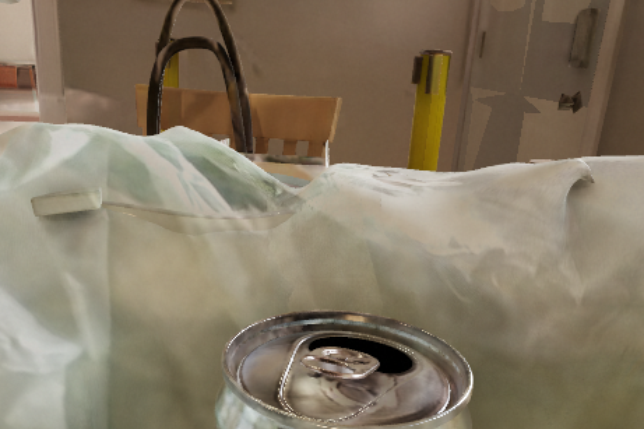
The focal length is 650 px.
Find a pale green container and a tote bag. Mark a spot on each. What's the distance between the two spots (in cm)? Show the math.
Pale green container: at (60, 200), depth ≈ 19.6 cm
Tote bag: at (231, 70), depth ≈ 101.7 cm
Gap across the image ≈ 30.2 cm
Depth gap = 101.7 - 19.6 = 82.1 cm
Straight-line distance = √(gap across the image² + depth gap²) = √(30.2² + 82.1²) = 87.5 cm
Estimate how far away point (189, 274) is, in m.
0.213
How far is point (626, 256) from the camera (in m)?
0.183
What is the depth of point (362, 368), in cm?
13.2
